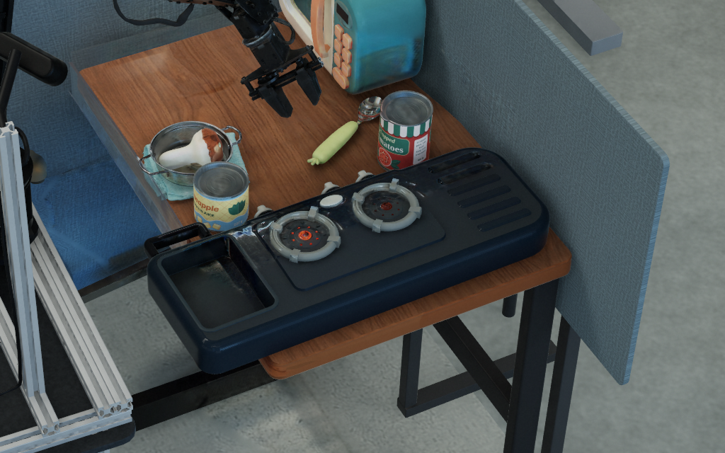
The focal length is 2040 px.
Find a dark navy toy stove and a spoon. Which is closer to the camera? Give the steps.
Dark navy toy stove: at (287, 267), depth ≈ 235.5 cm
Spoon: at (367, 107), depth ≈ 263.0 cm
Depths: 235.5 < 263.0
Answer: dark navy toy stove
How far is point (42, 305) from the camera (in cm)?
241.3
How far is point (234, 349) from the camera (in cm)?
228.0
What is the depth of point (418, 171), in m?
2.488
